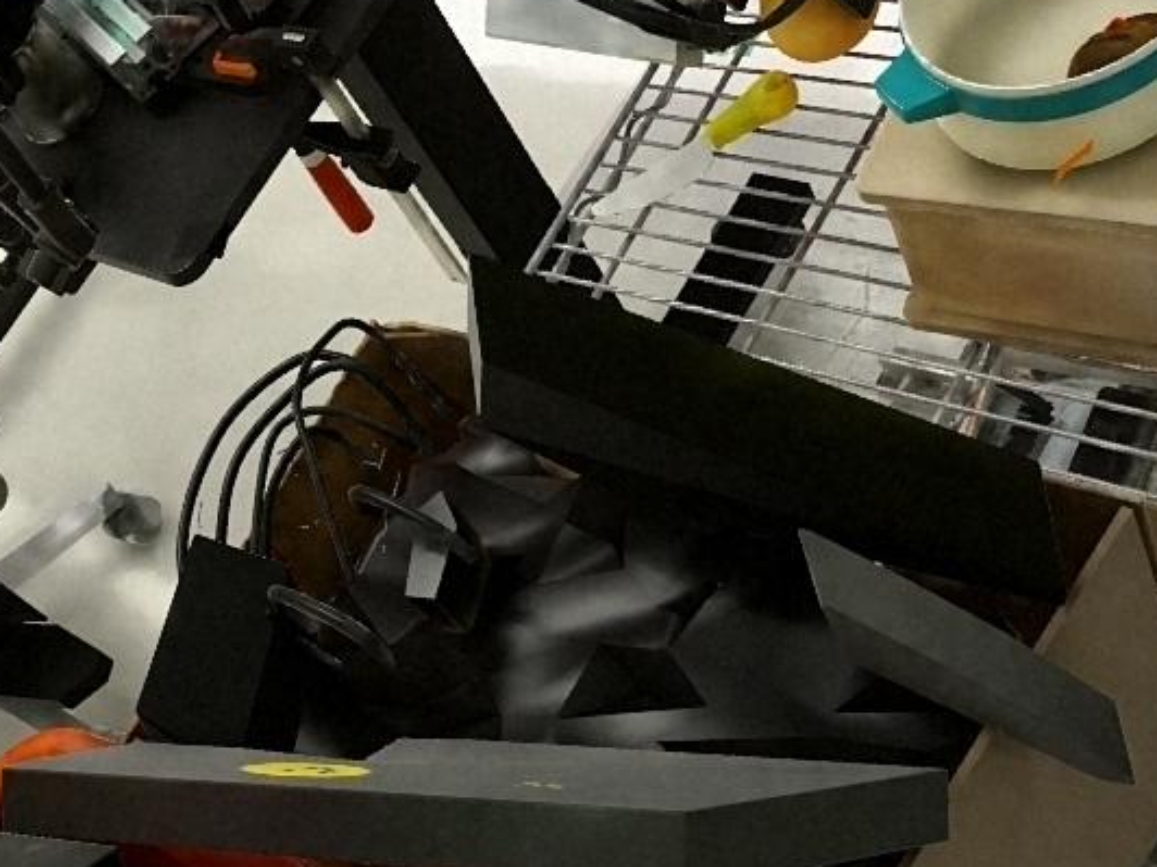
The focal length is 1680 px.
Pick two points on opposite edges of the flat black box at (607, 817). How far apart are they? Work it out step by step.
Physical size ≈ 30.3 cm
Opposite edges: (2, 780), (950, 838)
Size in pixels = √((950 - 2)² + (838 - 780)²) = 950 px
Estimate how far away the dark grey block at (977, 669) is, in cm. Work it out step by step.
Physical size ≈ 10.0 cm
Opposite edges: (815, 588), (1126, 743)
Size in pixels = √((1126 - 815)² + (743 - 588)²) = 347 px
Depth = focal length × physical size / size in pixels = 1680 × 10.0 / 347 = 48.4 cm
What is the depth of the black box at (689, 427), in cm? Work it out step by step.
Physical size ≈ 20.7 cm
Opposite edges: (470, 347), (1060, 564)
Size in pixels = √((1060 - 470)² + (564 - 347)²) = 629 px
Depth = focal length × physical size / size in pixels = 1680 × 20.7 / 629 = 55.3 cm
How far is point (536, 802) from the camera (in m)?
0.47
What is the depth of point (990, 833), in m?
0.55
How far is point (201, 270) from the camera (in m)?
1.09
